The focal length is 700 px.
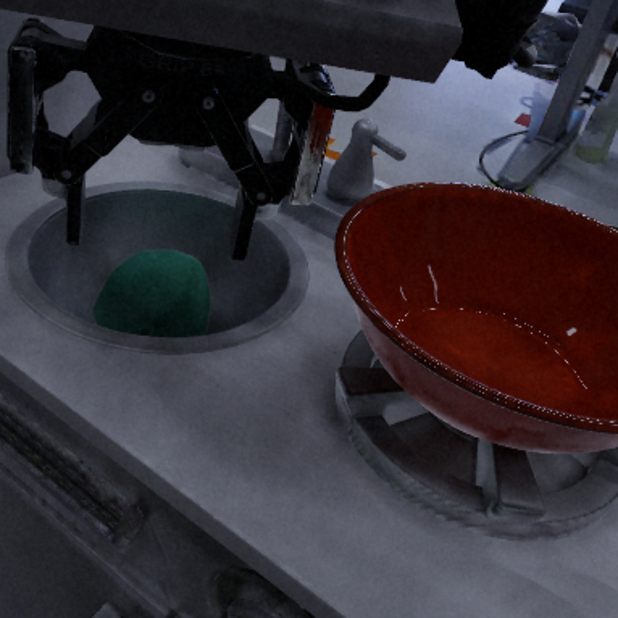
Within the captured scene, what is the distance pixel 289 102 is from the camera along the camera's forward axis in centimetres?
30.5

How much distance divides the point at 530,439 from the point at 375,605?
3.06 inches

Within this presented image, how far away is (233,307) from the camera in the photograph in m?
0.437

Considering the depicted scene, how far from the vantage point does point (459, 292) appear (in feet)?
1.151

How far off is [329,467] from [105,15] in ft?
0.623

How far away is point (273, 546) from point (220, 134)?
0.567 feet

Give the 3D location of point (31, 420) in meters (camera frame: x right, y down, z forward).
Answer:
(-0.128, 0.051, 0.318)

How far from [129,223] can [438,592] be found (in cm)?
29.1

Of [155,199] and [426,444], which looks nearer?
[426,444]

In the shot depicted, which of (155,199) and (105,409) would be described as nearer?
(105,409)

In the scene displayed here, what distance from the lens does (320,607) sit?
24.7 centimetres

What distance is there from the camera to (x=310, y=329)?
358mm

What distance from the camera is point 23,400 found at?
12.52 inches

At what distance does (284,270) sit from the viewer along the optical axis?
0.408 meters

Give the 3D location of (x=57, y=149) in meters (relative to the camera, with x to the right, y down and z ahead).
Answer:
(-0.116, -0.074, 0.312)

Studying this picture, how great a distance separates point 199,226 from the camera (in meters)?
0.451

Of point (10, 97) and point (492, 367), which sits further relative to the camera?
point (492, 367)
